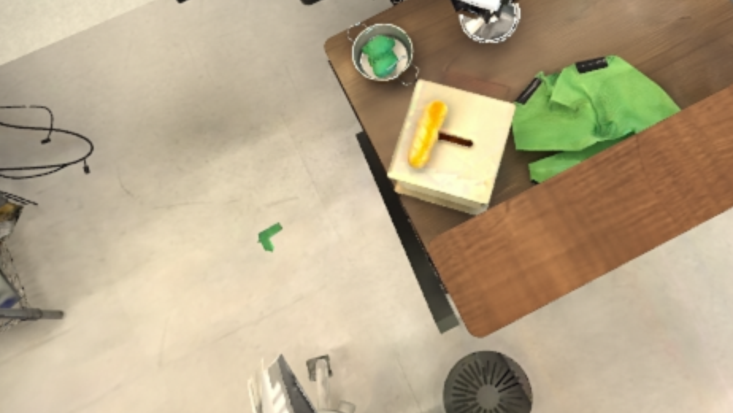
[request] How far away does the yellow bread loaf at column 419, row 154 sit from the point where this was shot in centimeters?
[reply] Its depth is about 84.8 cm.
[request] In terms of depth, which comes first from the camera: the green plush toy at column 379, row 57 or the wooden box at column 464, row 169?
[reply] The wooden box is closest.
[request] Tell which is farther away: the spot at column 662, row 138 or the spot at column 600, row 135.
[reply] Farther: the spot at column 600, row 135
[request] Need depth of the spot at column 449, row 45 from the camera. [centimeters]
[reply] Around 100.9 cm.
[request] the camera and the spot at column 422, row 32 more than 60 cm apart? Reply YES or NO.
[reply] YES
[request] Let me know the depth of the spot at column 472, row 383. [centimeters]
[reply] 157.5 cm or so.
